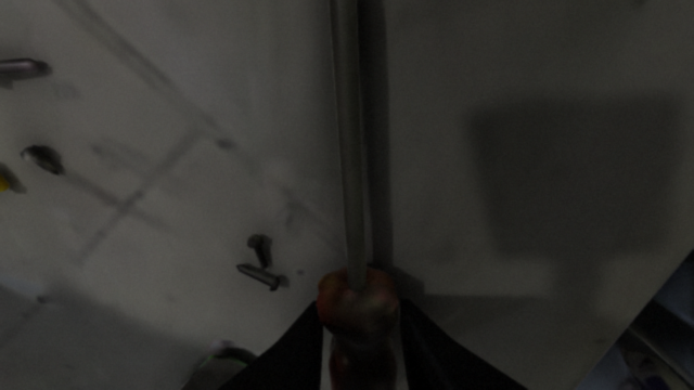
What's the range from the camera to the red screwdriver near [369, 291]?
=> around 8.9cm
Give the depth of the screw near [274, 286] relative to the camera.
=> around 10.5cm
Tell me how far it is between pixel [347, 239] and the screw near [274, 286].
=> around 4.0cm
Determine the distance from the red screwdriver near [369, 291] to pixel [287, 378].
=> around 3.4cm
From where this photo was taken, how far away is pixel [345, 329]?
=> around 8.6cm
